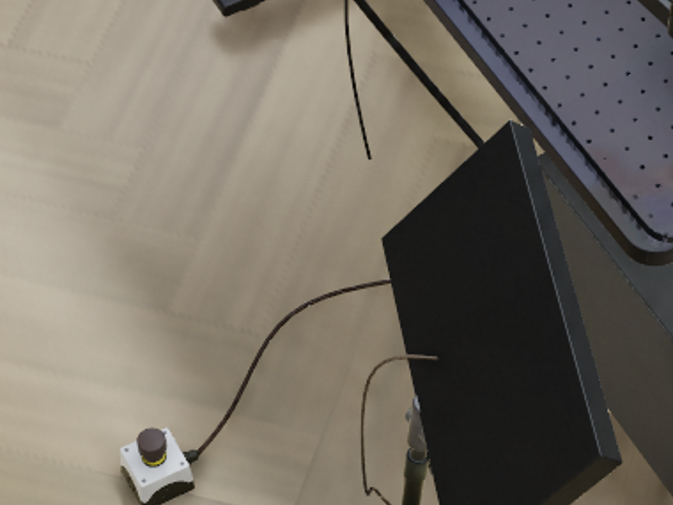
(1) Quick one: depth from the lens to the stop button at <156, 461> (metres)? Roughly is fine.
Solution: 3.4 meters.
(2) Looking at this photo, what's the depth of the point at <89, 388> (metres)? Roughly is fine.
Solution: 3.6 meters.
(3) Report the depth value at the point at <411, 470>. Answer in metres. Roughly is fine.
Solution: 2.4 meters.
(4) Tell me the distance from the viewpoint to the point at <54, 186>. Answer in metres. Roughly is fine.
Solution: 3.8 meters.
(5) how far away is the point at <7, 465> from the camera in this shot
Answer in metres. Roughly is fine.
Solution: 3.5 meters.
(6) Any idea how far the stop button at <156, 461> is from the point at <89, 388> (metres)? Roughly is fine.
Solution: 0.2 meters.
